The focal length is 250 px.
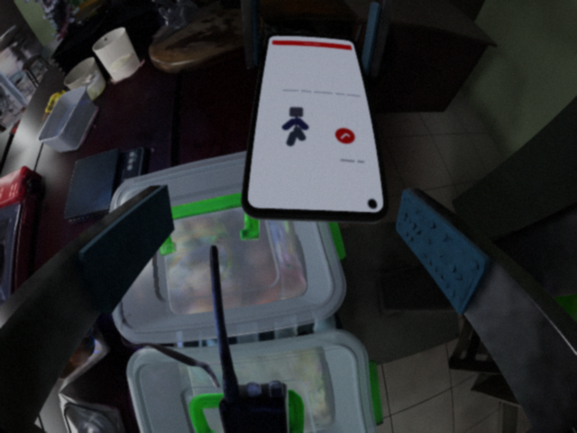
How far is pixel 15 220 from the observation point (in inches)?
12.12

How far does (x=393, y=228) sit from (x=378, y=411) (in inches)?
34.36

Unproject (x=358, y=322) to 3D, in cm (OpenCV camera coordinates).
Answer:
(26.6, 40.3, 87.3)

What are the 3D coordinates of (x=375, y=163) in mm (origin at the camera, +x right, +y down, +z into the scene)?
(47, -28, 127)

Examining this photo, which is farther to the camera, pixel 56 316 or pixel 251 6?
pixel 251 6

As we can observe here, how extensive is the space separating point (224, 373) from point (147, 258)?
132 millimetres

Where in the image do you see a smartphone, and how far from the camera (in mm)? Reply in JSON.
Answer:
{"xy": [302, 110], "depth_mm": 138}

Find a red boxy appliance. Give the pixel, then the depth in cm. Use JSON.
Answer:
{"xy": [17, 189], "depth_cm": 31.5}

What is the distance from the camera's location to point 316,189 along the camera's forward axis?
121mm

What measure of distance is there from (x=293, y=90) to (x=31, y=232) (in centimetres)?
62.3

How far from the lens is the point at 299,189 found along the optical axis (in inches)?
4.77

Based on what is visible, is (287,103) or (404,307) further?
(404,307)

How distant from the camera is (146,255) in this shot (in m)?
0.08

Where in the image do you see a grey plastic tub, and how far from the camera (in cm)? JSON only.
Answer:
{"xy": [68, 135], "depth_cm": 38.6}

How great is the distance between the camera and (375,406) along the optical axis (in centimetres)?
21.4

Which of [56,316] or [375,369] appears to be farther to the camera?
[375,369]

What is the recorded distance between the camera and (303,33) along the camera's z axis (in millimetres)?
167

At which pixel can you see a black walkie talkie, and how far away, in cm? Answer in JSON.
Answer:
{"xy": [268, 409], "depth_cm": 15.3}

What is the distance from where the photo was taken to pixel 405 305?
2.327ft

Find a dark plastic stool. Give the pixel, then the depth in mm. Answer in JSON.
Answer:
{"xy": [473, 364], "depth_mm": 860}

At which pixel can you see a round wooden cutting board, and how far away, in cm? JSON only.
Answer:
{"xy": [198, 50], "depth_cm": 47.4}

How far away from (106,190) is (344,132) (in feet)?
1.39

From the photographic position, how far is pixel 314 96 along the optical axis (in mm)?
142
